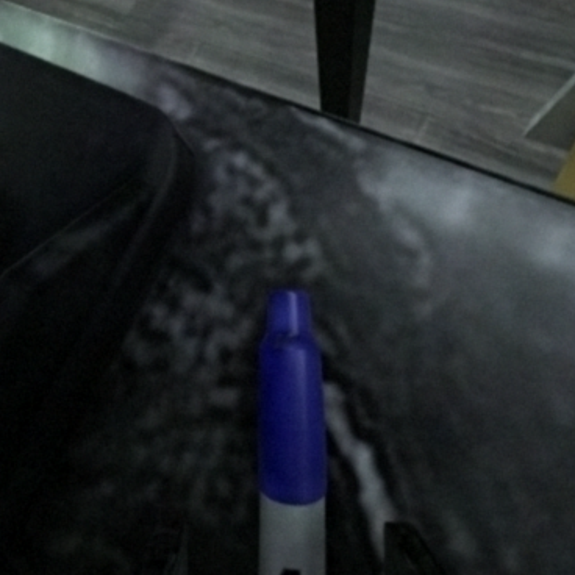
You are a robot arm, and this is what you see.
Taking depth into account, what's the distance between point column 86, row 508 and point column 119, row 277? Approx. 8.8 centimetres
Distance from camera to point column 86, row 508: does it exceed 28 centimetres? True or false? False
How far back from the lens is point column 411, row 369? Approx. 10.7 centimetres
Say the depth of point column 178, row 174. Approx. 11.1 centimetres
